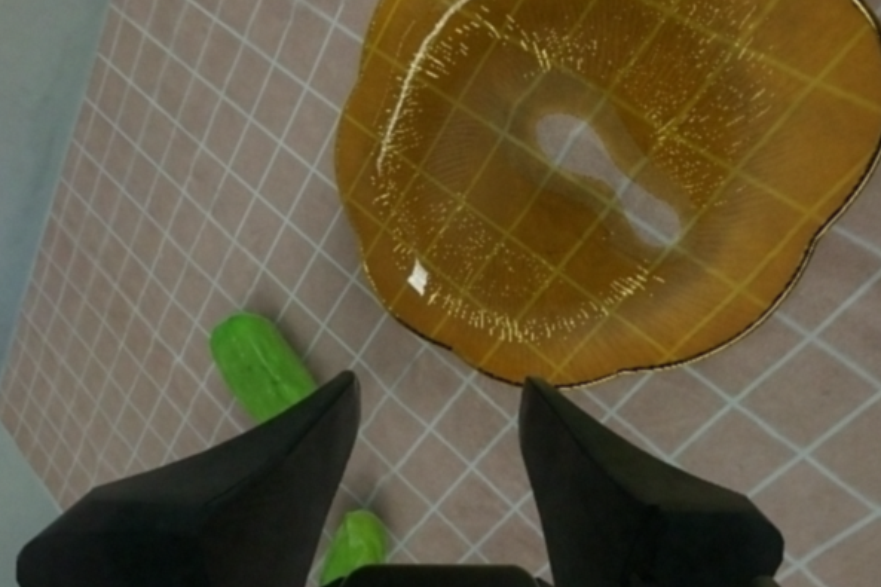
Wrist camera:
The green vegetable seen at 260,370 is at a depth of 23.2 centimeters.
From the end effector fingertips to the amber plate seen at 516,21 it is 21.5 centimeters.
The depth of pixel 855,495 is 16.0 centimeters.
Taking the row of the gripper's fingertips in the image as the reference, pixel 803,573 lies below it.
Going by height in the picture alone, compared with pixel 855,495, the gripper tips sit higher.
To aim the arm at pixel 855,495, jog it 20.4 centimeters to the right and 7.2 centimeters down.
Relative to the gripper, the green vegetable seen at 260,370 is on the left.
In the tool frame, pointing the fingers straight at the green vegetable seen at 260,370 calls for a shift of 13.8 centimeters to the left and 5.0 centimeters down.
